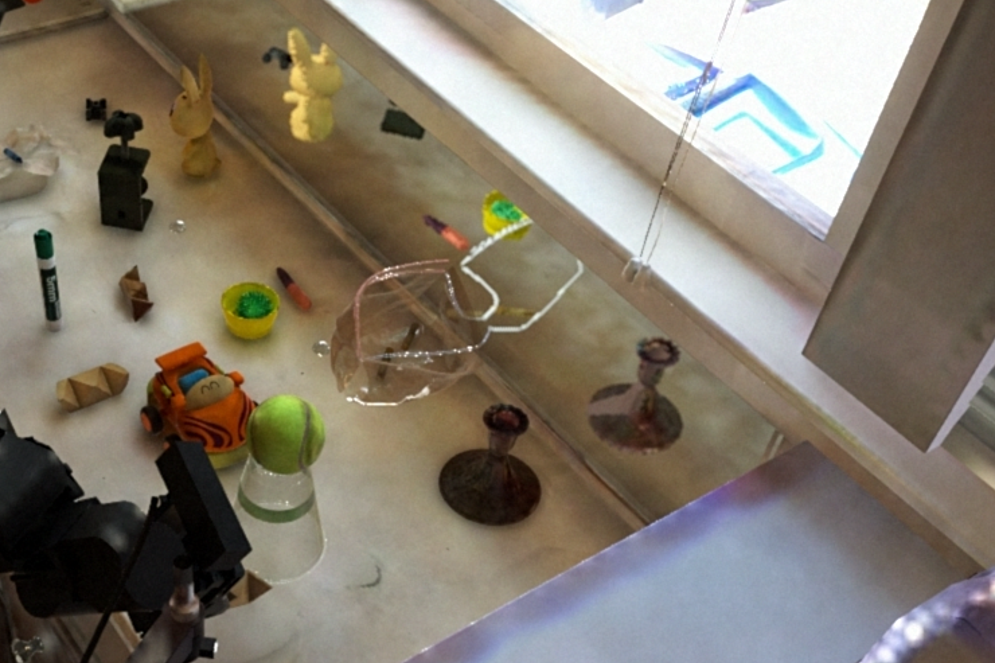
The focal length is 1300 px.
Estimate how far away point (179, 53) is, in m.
1.626
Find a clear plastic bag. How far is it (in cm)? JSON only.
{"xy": [391, 291], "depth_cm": 129.2}
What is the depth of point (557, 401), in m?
1.231
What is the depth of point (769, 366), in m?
0.926
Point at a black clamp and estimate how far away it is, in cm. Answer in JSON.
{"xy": [131, 182], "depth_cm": 138.8}
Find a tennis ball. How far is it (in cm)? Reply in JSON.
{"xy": [277, 448], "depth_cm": 102.1}
